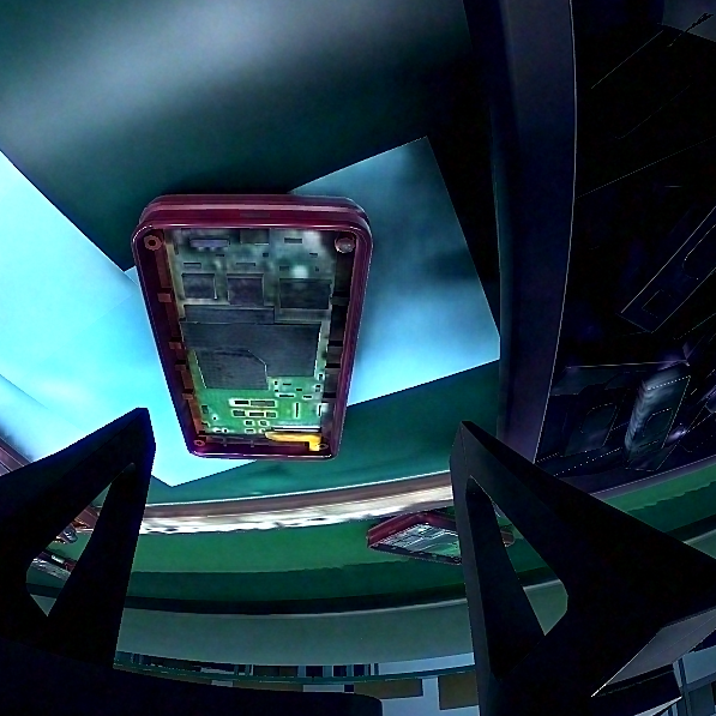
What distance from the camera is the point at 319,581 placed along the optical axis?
43.3cm

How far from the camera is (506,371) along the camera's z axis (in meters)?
0.112

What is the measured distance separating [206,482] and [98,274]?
0.455ft

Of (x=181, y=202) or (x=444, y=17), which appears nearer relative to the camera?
(x=444, y=17)

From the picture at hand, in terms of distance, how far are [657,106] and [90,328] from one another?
16.5cm

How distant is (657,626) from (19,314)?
180 millimetres

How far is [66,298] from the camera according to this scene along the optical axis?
12.7cm

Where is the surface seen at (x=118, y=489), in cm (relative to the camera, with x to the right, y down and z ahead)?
(-5.6, 3.2, 9.8)

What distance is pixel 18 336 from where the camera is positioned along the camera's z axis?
5.43 inches

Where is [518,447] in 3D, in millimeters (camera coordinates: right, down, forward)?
(49, 27, 136)

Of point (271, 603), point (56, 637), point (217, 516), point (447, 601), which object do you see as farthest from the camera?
point (271, 603)

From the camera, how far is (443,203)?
4.54 inches

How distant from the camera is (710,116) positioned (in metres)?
0.067

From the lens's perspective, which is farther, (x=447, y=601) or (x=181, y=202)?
(x=447, y=601)

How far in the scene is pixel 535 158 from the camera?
0.068m

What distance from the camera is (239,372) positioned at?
0.140 m

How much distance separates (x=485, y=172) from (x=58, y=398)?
17.7 centimetres

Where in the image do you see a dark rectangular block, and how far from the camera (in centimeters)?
(708,229), 7.3 centimeters
